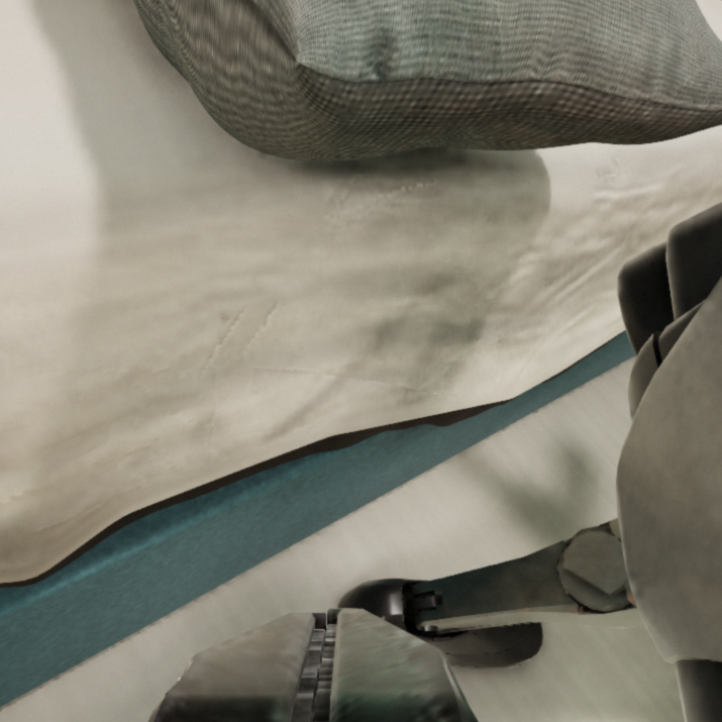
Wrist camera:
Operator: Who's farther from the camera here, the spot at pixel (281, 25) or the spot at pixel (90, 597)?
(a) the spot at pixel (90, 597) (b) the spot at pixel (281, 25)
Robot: a
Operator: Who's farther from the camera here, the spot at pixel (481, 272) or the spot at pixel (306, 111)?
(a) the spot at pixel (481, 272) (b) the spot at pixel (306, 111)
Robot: a
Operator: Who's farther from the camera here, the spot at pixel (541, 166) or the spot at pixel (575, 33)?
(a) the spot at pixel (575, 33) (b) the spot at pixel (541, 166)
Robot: b
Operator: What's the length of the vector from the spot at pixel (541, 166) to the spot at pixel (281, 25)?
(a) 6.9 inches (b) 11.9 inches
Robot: b
